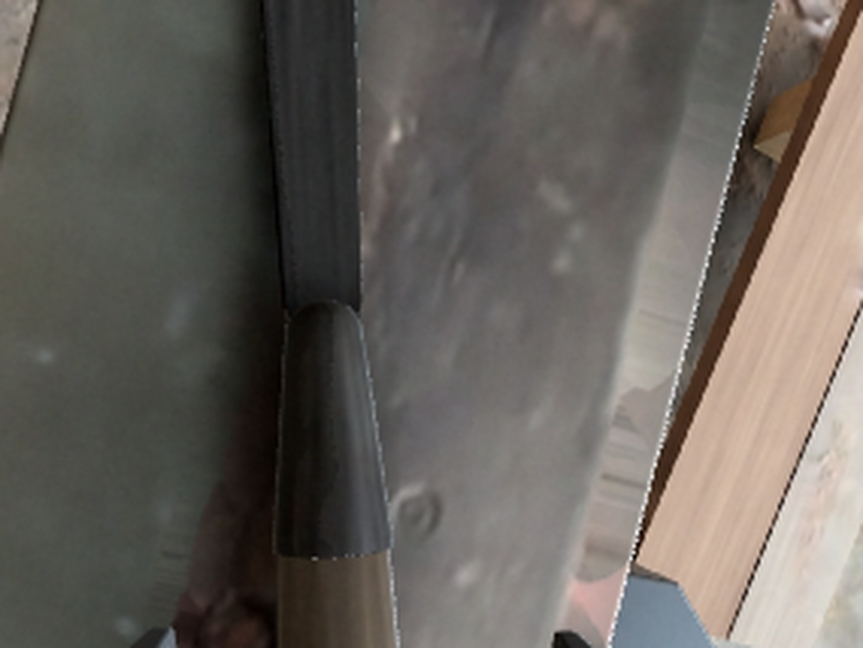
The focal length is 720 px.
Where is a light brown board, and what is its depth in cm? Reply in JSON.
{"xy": [719, 507], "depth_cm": 55.3}
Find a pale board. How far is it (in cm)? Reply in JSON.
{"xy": [813, 489], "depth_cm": 56.6}
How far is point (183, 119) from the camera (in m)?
0.164
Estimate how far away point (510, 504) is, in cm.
18.3
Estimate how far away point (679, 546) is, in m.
0.548
